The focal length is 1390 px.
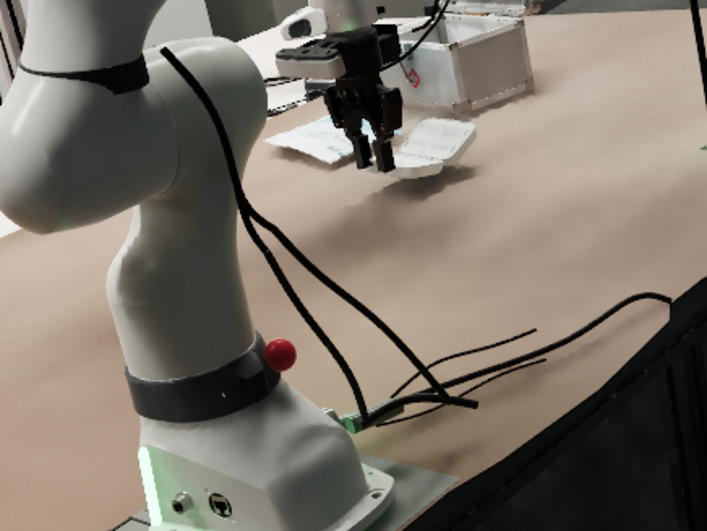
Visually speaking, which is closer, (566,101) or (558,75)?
(566,101)

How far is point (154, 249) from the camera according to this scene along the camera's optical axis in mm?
1115

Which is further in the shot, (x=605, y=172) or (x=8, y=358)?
(x=605, y=172)

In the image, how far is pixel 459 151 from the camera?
1.968 m

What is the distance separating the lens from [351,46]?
183.9 centimetres

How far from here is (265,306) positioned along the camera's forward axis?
1661 mm

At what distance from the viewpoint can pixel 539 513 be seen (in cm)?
251.6

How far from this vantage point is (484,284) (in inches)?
62.00

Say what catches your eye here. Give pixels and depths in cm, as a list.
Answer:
- white open case (445, 148): 198.0 cm

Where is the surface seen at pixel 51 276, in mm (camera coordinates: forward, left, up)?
(1950, 422, -16)

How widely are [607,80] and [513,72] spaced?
0.512ft

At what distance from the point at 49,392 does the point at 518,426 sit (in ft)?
1.885

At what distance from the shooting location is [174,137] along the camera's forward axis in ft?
3.504

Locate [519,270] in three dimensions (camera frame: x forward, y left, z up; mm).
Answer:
(1593, -190, -6)

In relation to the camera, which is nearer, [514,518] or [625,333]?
[625,333]

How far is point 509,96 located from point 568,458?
755 millimetres

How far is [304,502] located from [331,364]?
0.368m

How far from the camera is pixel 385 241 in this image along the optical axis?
1789mm
